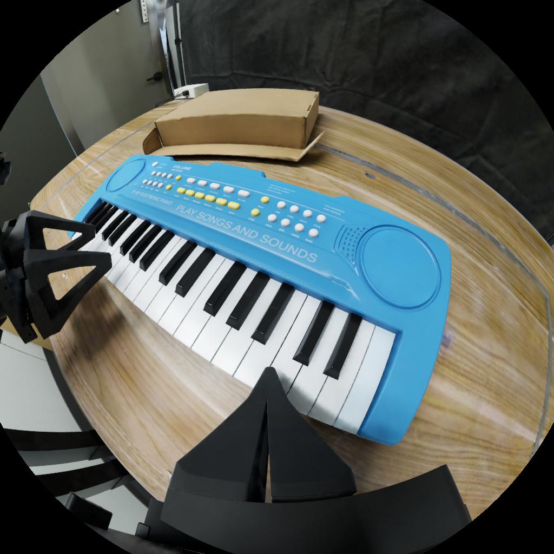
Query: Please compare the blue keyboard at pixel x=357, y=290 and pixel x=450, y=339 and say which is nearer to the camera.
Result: blue keyboard at pixel x=357, y=290
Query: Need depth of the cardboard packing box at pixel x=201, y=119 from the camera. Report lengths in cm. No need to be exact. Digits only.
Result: 27
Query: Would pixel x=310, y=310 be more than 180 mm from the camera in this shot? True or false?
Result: False
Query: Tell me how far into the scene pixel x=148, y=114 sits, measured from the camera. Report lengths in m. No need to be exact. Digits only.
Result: 0.51
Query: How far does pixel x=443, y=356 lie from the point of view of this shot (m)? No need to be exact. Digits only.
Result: 0.15
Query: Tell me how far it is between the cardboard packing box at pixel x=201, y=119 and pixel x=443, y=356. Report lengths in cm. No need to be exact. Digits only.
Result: 45
